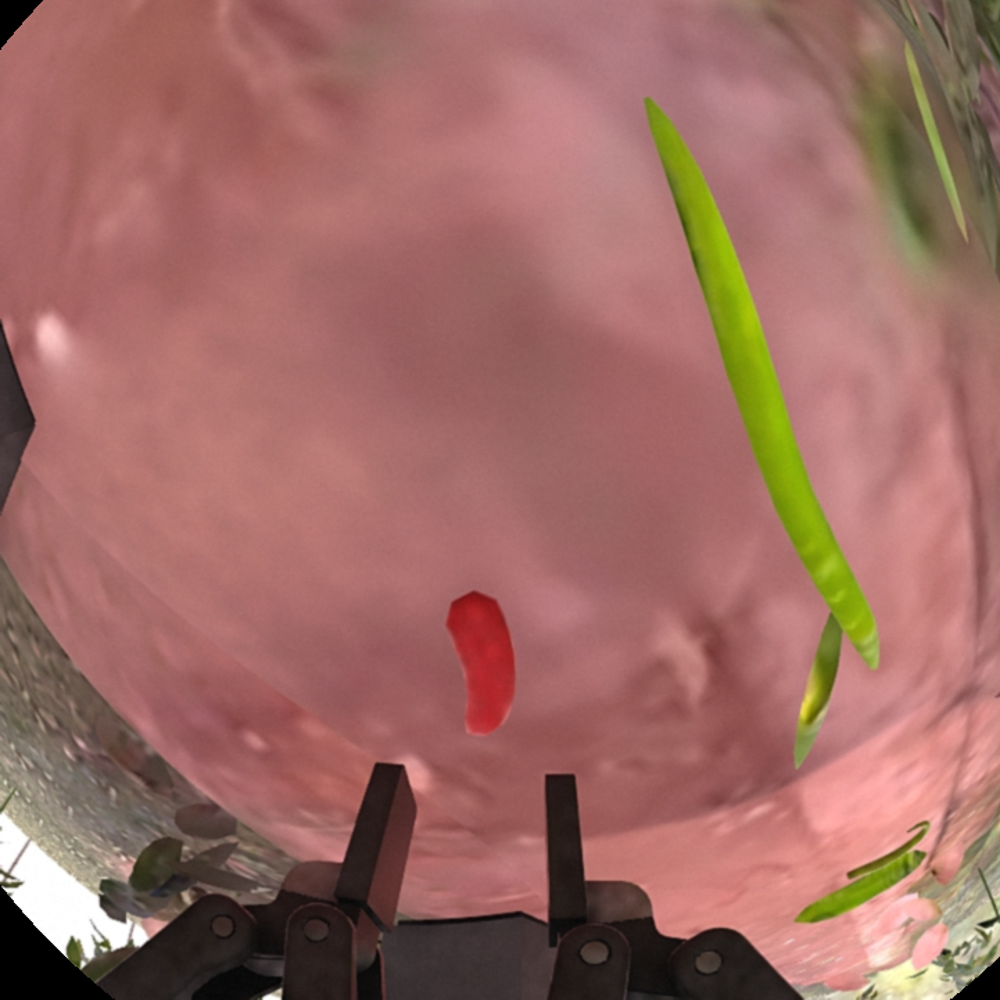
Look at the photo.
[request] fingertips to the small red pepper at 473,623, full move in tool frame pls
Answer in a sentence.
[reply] Move the gripper 0.1 inches to the left, 1.0 inches up and 1.6 inches forward.
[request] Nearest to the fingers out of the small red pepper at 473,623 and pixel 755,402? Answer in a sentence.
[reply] It's the small red pepper at 473,623 that's closer.
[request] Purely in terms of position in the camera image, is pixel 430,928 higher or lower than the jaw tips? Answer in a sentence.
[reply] In the camera image, pixel 430,928 appears lower than the jaw tips.
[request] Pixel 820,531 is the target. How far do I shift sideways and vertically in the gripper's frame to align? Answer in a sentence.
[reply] To line the gripper up with pixel 820,531 in its own frame, it should move 3.8 inches to the right and 2.0 inches up.
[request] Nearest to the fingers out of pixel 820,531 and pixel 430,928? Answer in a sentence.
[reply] It's pixel 820,531 that's closer.
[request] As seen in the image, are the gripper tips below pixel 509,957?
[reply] No.
